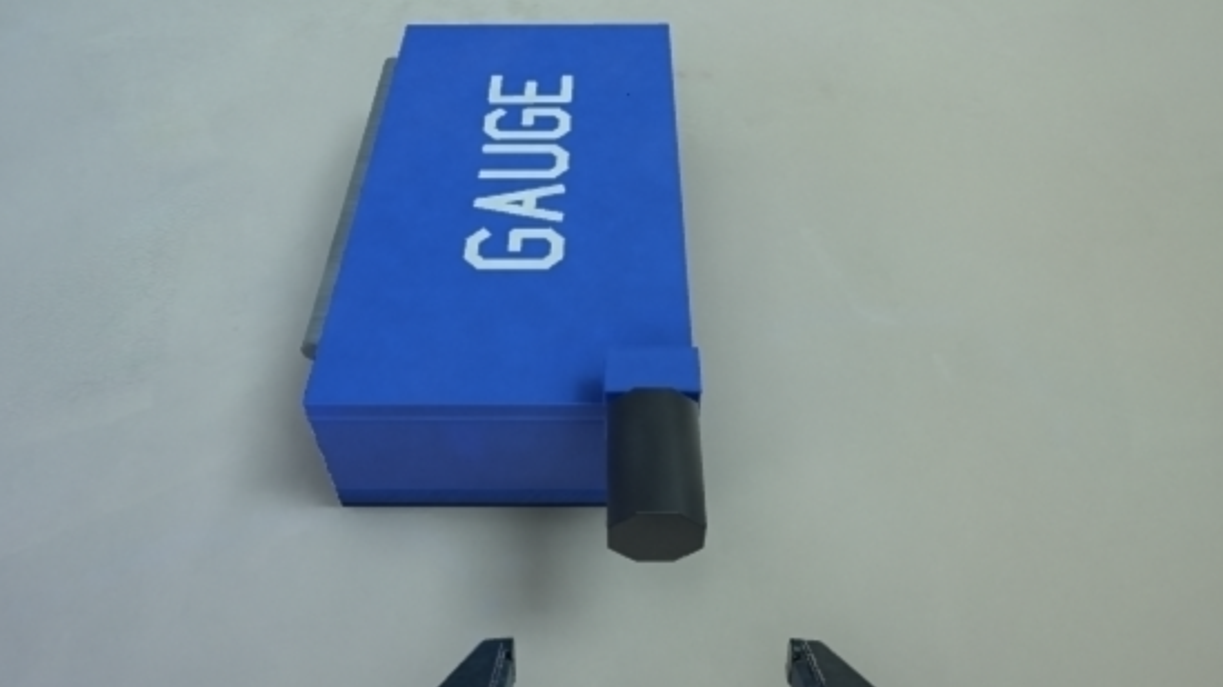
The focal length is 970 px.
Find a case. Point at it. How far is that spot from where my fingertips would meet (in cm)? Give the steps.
Where the fingertips would meet: pixel (650, 652), depth ≈ 11.0 cm
Case: pixel (503, 279), depth ≈ 16.5 cm
Forward = object depth - fingertip depth = 16.5 - 11.0 = 5.5 cm
Right of the fingertips ≈ -2.3 cm
Down from the fingertips ≈ -3.9 cm
Straight-line distance = √(forward² + right² + down²) = √(5.5² + (-2.3)² + (-3.9)²) = 7.1 cm
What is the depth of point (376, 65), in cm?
26.4
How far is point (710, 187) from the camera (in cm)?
22.8
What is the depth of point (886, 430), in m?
0.18
